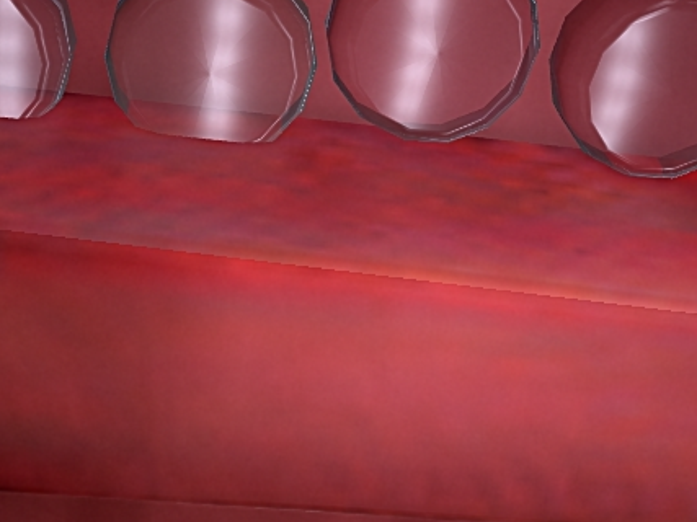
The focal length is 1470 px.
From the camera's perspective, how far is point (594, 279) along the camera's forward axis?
0.290 feet

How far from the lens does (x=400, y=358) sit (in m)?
0.087

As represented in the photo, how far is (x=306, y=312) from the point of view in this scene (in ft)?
0.282

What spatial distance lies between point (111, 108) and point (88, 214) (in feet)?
0.055

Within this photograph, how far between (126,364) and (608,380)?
29 mm

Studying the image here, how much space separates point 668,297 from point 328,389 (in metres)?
0.021

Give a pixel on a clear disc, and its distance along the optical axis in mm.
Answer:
(214, 20), 95 mm

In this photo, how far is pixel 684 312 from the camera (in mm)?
87

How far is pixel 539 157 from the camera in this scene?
10.4 cm

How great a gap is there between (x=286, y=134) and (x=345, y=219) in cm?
1.3

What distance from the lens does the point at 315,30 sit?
102mm

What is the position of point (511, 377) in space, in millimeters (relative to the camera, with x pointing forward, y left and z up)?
(88, -10, -7)

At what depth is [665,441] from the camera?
3.55 inches

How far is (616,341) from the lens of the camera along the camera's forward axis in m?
0.087

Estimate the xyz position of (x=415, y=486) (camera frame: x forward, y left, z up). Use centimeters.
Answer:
(9.1, -0.4, -1.4)
